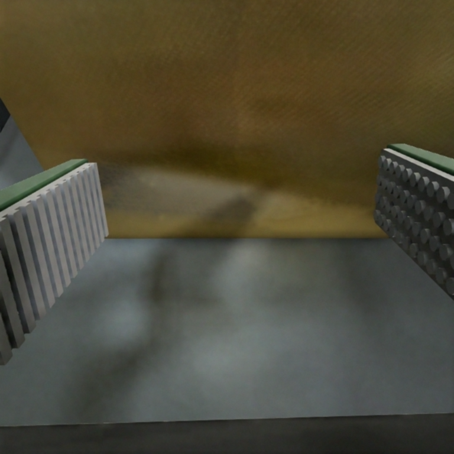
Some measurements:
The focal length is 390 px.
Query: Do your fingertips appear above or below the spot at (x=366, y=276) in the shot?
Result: above
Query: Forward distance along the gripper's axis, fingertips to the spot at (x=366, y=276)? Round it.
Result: 4 cm
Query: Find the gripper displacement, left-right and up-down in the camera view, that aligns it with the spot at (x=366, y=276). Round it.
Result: right: 6 cm, then down: 5 cm
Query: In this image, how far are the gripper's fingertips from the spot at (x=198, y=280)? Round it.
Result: 7 cm
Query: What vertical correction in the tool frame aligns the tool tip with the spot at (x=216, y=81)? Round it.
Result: up: 3 cm
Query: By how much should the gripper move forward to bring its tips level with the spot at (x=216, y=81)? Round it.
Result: 1 cm
